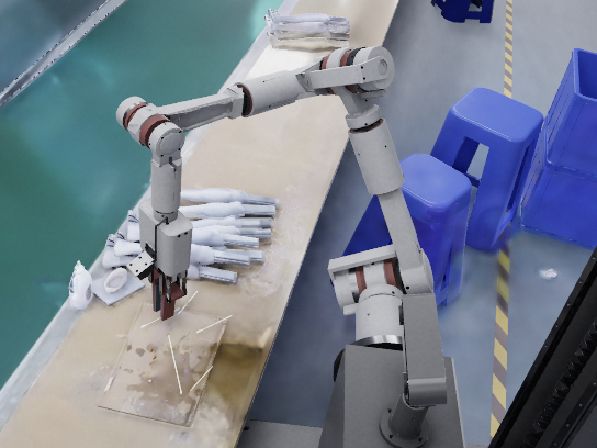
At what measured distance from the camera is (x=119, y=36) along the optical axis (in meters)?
1.862

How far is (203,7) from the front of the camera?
2.078 metres

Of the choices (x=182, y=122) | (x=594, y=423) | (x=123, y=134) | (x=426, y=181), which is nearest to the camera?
(x=594, y=423)

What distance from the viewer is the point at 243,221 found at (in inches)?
51.55

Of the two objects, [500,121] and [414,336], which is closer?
[414,336]

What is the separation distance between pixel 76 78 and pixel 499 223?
1.538 metres

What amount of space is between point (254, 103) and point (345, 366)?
15.83 inches

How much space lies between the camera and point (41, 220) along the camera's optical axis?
1290 millimetres

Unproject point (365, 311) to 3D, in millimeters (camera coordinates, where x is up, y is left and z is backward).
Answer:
(-148, -114, -1172)

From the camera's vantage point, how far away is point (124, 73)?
172.5cm

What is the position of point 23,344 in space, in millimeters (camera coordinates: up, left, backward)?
(-181, 413, -1078)

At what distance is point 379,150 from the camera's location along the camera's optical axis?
3.704 ft

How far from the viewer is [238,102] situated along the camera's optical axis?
3.308ft

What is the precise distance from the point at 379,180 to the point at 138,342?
1.514 ft

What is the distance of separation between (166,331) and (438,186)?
3.711 ft

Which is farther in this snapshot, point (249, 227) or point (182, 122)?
point (249, 227)

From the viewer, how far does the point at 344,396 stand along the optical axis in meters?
0.960
